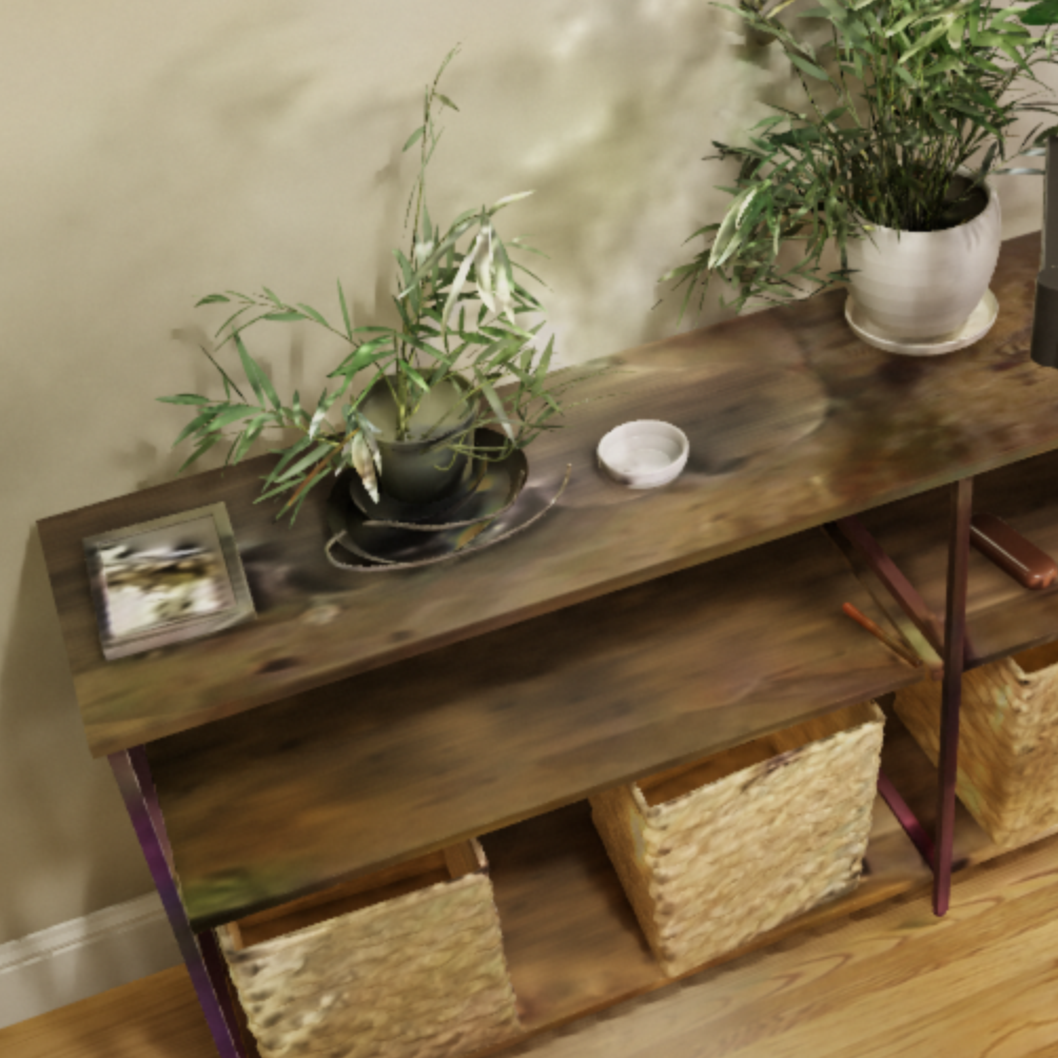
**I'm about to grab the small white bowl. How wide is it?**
approximately 0.3 feet

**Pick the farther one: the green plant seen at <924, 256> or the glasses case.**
the glasses case

